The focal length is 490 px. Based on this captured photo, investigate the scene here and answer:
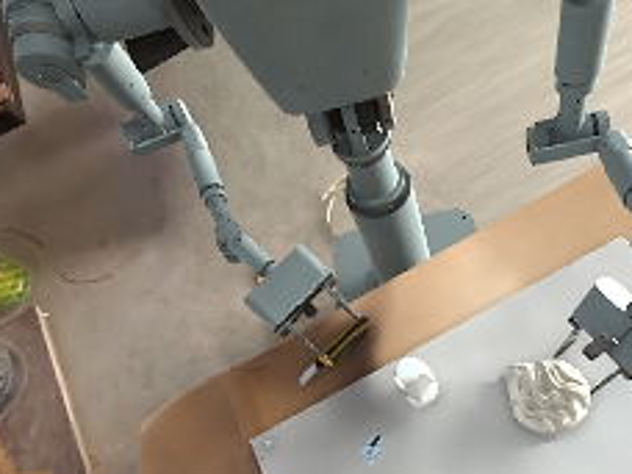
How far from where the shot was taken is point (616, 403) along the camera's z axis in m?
0.807

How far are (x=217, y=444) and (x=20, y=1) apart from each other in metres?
0.810

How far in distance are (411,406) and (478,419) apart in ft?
0.450

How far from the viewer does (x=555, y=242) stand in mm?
1034

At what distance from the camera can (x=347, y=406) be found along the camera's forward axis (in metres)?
0.974

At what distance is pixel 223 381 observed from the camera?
1.118 meters

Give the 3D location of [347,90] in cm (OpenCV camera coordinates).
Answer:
(5.9, -21.6, 84.9)

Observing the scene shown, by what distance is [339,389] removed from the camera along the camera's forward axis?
1.018m

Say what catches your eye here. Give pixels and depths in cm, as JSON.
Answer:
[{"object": "crumpled rag", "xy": [555, 400], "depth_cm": 79.9}]

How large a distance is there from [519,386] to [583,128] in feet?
1.575

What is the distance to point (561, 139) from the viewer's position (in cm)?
89.9

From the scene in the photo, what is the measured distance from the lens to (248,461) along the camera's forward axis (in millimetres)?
999

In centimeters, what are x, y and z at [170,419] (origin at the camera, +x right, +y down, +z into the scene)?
(-34.6, 44.8, 116.1)

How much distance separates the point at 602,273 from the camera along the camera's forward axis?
37.29 inches
